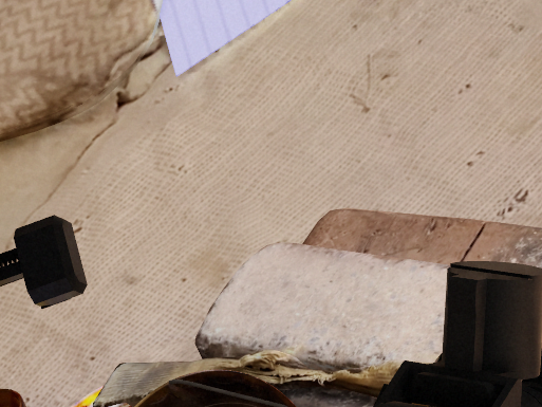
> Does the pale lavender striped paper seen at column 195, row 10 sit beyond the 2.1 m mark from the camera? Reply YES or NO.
YES.
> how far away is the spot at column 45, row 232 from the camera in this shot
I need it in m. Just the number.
3.02
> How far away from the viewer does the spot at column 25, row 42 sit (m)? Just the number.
3.67
